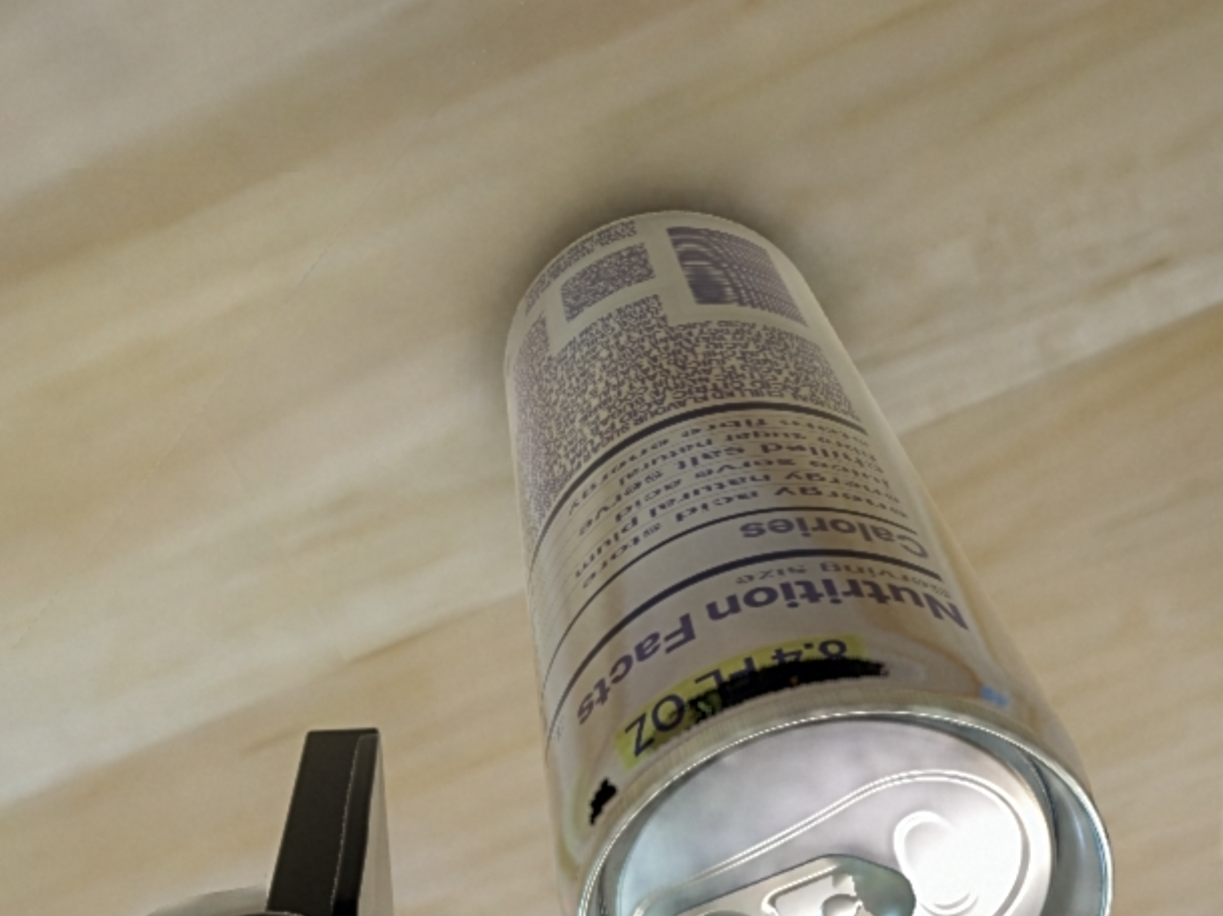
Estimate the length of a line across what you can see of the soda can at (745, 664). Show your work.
Physical size ≈ 4.8 cm
Endpoints: (539, 733), (984, 585)
Size in pixels = √((984 − 539)² + (733 − 585)²) = 469 px
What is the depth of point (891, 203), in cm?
25.6
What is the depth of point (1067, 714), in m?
0.306
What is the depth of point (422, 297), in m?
0.261
